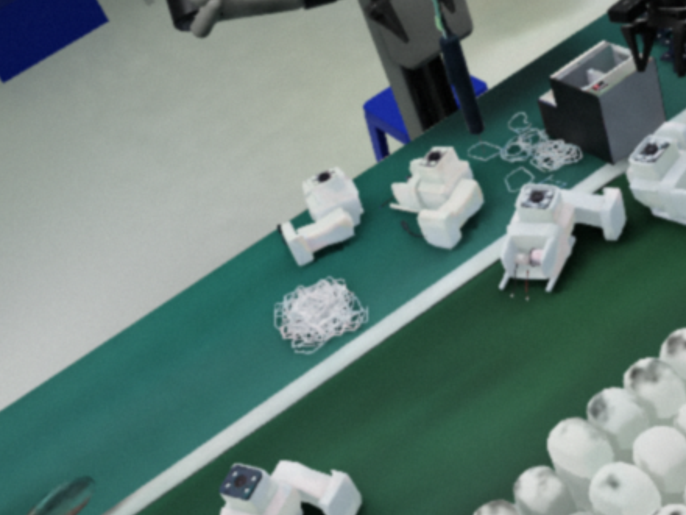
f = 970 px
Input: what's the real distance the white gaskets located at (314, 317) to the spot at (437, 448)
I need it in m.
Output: Around 0.39 m.
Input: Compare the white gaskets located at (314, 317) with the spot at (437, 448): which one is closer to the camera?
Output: The spot at (437, 448).
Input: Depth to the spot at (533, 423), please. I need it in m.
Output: Around 1.34 m.
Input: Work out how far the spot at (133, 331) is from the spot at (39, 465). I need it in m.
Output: Around 0.31 m.
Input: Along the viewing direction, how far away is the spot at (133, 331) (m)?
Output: Around 1.84 m.
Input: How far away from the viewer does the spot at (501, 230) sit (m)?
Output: Around 1.67 m.
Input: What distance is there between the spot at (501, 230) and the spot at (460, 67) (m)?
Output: Around 0.29 m.
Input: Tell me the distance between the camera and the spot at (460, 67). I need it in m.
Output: Around 1.69 m.
